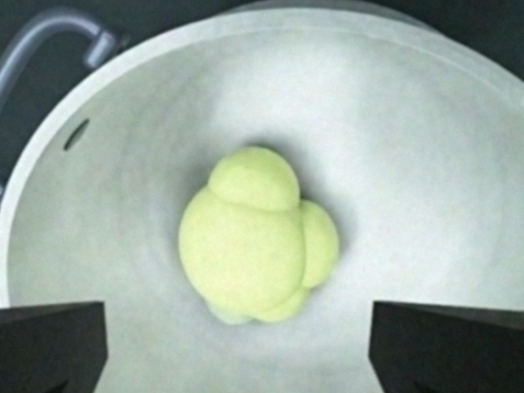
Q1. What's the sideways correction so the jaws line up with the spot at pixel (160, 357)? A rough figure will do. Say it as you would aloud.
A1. Left two centimetres.

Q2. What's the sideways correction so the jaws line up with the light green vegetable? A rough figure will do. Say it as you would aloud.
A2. Right one centimetre.

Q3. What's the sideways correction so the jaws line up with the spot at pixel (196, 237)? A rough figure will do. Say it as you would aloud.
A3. Left one centimetre.

